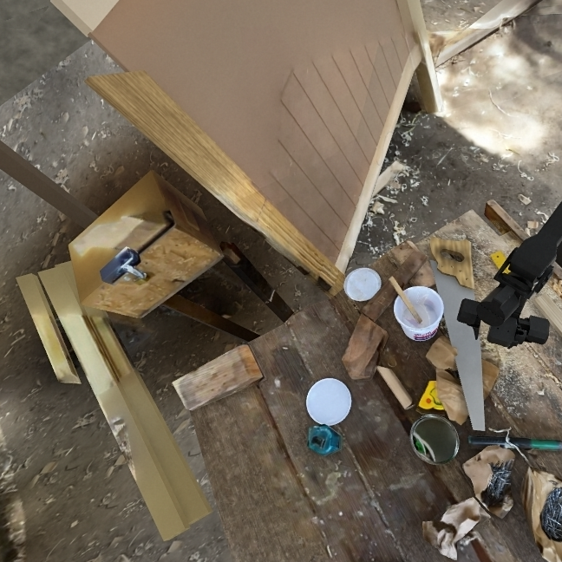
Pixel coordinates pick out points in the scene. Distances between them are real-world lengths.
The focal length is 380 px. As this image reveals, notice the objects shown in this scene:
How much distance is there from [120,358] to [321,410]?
42.26 inches

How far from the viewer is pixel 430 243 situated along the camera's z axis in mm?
1094

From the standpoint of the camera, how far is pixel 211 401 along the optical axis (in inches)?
44.90

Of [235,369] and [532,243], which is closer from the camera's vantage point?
[532,243]

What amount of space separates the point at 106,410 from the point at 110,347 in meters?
0.314

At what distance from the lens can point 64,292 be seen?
6.448 feet

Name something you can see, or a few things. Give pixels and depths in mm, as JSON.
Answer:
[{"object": "white plastic lid", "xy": [367, 279], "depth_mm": 1151}, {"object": "handsaw", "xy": [468, 349], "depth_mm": 919}, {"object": "brown paper bag", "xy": [553, 526], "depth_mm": 723}, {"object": "white plastic bucket", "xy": [429, 307], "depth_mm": 1005}]

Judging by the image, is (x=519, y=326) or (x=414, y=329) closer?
(x=519, y=326)

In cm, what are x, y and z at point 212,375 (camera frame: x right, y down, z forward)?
(-19.7, 28.4, 115.2)

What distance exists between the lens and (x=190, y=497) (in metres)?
1.348

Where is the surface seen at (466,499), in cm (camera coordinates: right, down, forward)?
(40.7, 48.1, 77.9)

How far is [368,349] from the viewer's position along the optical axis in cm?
99.6

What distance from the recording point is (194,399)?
1.138 metres

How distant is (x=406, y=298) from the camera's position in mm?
969

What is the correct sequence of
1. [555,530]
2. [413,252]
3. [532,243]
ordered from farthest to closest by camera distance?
[413,252] → [555,530] → [532,243]

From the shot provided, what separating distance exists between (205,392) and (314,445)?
366 millimetres

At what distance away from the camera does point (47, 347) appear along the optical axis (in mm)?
1867

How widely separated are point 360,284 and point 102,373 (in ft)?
3.791
